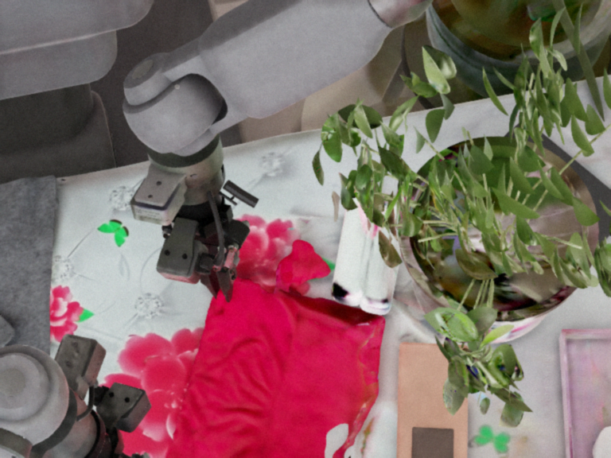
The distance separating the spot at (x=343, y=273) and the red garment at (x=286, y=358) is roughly 11 centimeters.
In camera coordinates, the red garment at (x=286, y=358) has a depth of 262 centimeters.
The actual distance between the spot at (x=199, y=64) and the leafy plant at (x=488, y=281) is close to 43 centimeters.
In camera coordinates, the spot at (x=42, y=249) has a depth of 266 centimeters.
